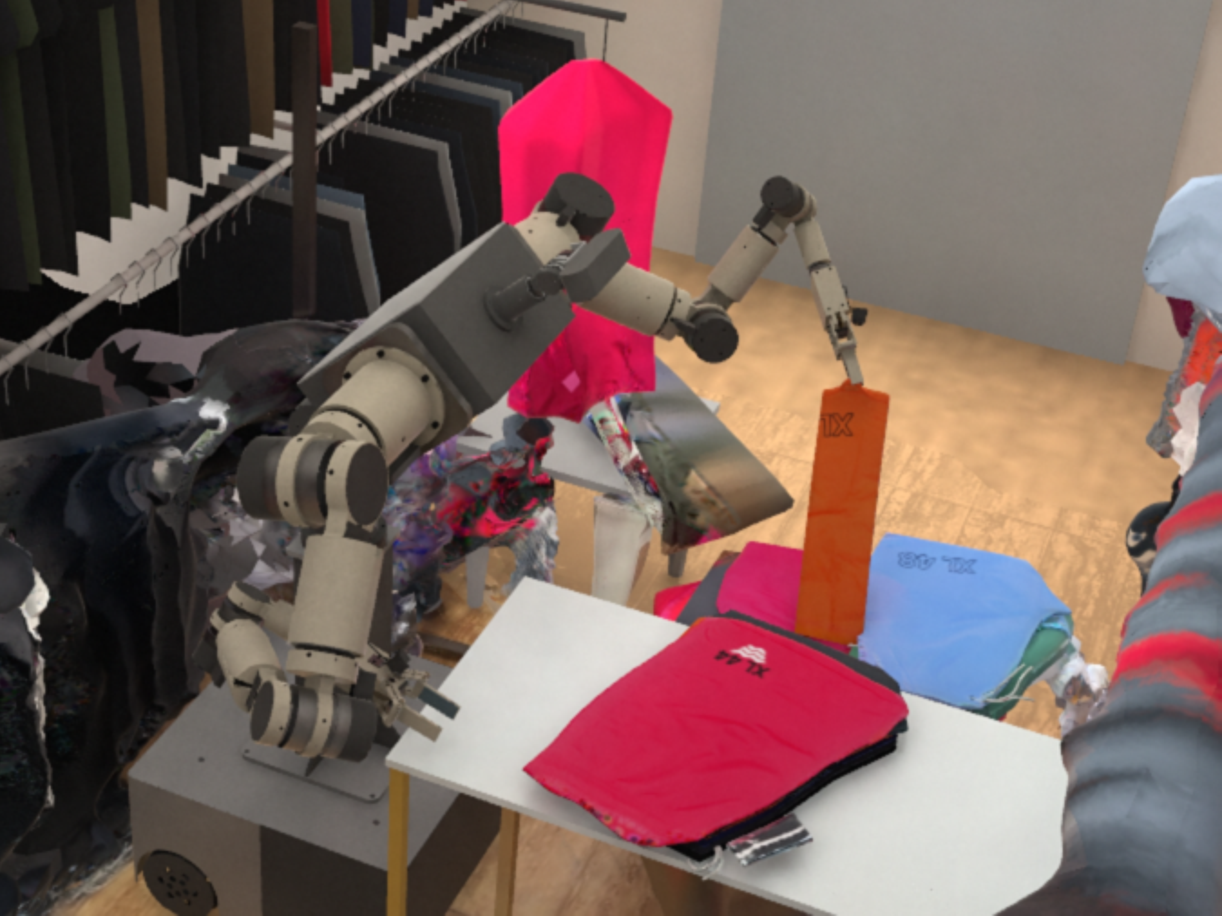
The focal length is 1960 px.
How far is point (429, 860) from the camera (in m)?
3.144
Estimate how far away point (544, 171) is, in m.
3.201
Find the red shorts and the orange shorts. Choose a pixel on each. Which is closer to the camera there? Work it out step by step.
Red shorts: at (656, 735), depth ≈ 259.4 cm
Orange shorts: at (848, 424), depth ≈ 322.5 cm
Depths: 259.4 < 322.5
Closer: red shorts
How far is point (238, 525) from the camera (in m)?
3.495
